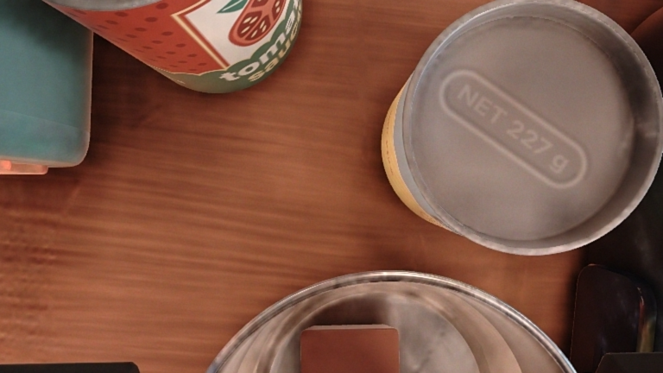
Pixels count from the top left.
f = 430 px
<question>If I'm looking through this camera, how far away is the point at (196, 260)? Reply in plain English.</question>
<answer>Depth: 0.166 m.</answer>
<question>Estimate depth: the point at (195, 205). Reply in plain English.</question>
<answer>About 0.165 m from the camera.</answer>
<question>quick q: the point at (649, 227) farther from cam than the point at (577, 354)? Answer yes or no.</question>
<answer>No.</answer>
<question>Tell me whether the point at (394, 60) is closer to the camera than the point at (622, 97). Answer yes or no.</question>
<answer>No.</answer>
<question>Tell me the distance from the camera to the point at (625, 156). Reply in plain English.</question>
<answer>Around 0.114 m.</answer>
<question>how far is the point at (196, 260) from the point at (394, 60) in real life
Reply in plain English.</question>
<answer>Looks like 0.109 m.</answer>
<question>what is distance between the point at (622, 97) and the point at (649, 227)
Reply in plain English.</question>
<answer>Looks like 0.045 m.</answer>
